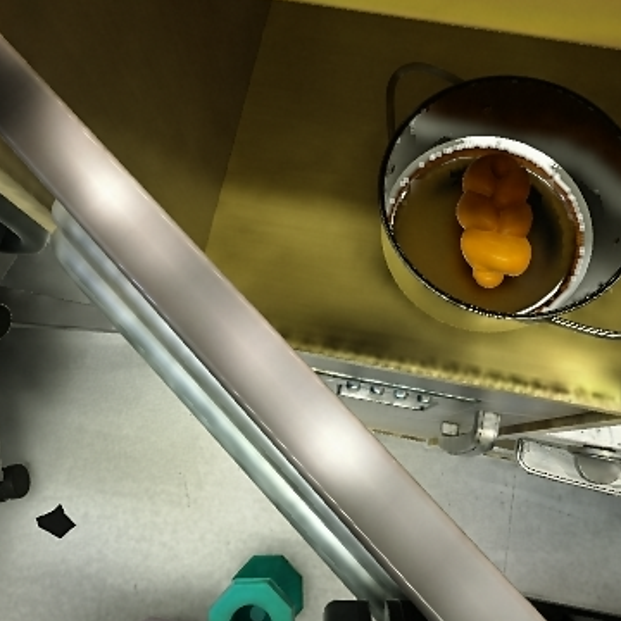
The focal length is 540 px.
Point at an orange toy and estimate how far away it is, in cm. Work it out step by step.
Pixel: (508, 249)
Edge pixels: (495, 153), (495, 286)
Size in the image = 286 − 153 = 133 px
Real size ≈ 7.7 cm
Distance = focal length × real size / size in the image = 540 × 7.7 / 133 = 31.3 cm
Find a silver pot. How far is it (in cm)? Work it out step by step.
Pixel: (530, 128)
Edge pixels: (511, 329), (526, 75)
Size in the image = √((526 − 511)² + (329 − 75)²) = 254 px
Real size ≈ 13.1 cm
Distance = focal length × real size / size in the image = 540 × 13.1 / 254 = 27.9 cm
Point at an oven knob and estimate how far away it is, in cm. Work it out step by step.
Pixel: (606, 466)
Edge pixels: (574, 466), (620, 474)
Size in the image = √((620 − 574)² + (474 − 466)²) = 47 px
Real size ≈ 4.3 cm
Distance = focal length × real size / size in the image = 540 × 4.3 / 47 = 49.4 cm
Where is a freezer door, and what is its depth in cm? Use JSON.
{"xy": [399, 537], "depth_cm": 5.7}
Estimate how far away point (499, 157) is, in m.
0.31
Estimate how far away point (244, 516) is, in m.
1.00
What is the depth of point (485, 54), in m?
0.35
